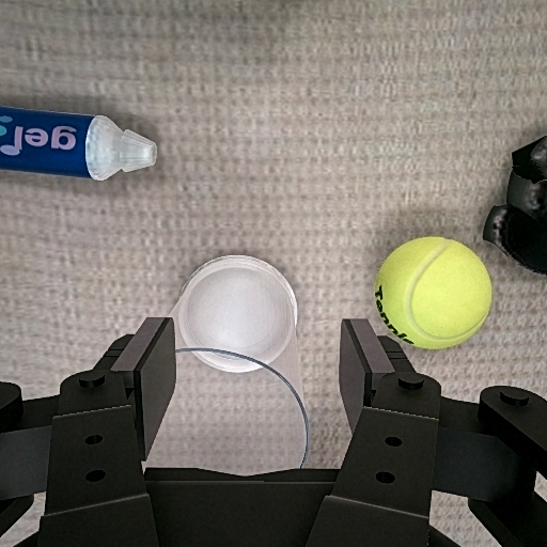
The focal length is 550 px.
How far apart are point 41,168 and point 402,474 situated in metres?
0.286

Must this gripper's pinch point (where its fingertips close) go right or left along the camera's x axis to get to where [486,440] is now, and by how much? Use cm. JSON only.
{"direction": "right", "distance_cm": 4.4}

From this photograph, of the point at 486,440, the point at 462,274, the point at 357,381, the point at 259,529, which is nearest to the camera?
the point at 259,529

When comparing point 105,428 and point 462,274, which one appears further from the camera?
point 462,274

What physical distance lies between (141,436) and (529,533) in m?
0.079

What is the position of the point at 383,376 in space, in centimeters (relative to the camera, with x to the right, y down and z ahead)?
(2.3, 2.1, 11.2)

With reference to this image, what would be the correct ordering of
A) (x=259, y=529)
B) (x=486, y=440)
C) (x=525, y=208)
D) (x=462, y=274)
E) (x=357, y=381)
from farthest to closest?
(x=525, y=208) → (x=462, y=274) → (x=357, y=381) → (x=486, y=440) → (x=259, y=529)

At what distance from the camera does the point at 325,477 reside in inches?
3.29

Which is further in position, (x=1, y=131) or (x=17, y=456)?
(x=1, y=131)

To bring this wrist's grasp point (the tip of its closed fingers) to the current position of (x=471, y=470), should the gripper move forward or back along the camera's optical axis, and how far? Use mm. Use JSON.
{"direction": "back", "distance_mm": 47}

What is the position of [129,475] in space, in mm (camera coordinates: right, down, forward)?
(-19, 27, 72)

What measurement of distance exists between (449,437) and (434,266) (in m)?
0.198

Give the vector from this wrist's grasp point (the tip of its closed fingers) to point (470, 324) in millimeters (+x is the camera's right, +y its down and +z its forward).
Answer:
(111, 4, 144)

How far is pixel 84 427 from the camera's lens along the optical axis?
0.083 m

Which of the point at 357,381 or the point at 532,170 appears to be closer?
the point at 357,381

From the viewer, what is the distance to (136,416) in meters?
0.119

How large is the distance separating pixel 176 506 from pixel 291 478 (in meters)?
0.018

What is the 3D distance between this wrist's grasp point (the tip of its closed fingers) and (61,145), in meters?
0.202

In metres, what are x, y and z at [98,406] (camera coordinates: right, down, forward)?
(-0.032, 0.024, 0.100)

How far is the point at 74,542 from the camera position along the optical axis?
57 millimetres

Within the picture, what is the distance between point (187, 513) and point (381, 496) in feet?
0.086

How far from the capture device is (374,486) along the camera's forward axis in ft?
0.231

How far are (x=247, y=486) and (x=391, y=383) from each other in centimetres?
4.2

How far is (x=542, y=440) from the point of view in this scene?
90 mm

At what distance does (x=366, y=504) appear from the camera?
6.4cm

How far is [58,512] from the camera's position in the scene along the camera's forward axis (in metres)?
0.065

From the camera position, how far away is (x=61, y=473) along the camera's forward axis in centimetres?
7.2
